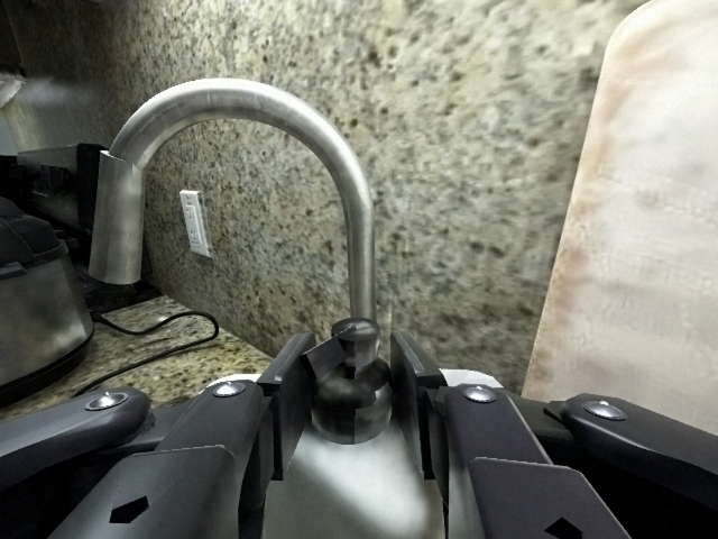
Operator: Out of the point at x=128, y=298 and the power cord seen at x=89, y=386, which is closer in?
Robot: the power cord seen at x=89, y=386
Operator: In this picture, how far from the camera is the point at x=306, y=414?
Robot: 3.3 inches
Operator: Please report the distance between the lens and the point at x=614, y=134.
Robot: 6.1 inches
